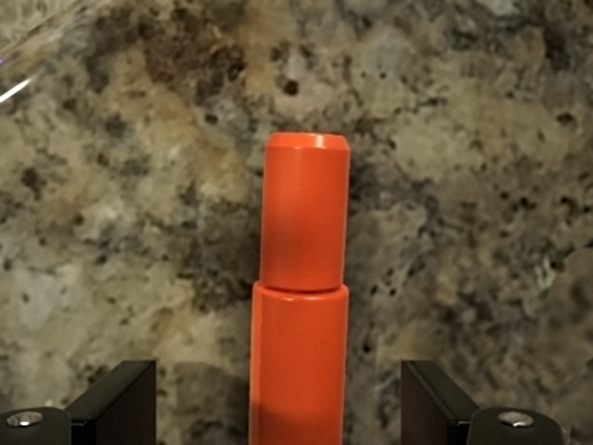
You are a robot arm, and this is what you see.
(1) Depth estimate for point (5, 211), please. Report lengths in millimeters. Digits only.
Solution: 125
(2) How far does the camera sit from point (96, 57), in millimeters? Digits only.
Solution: 123
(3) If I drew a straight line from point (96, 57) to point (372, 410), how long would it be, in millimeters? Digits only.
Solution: 111
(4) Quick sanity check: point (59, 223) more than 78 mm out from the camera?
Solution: yep
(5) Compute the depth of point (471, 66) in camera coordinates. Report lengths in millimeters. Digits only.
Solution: 132
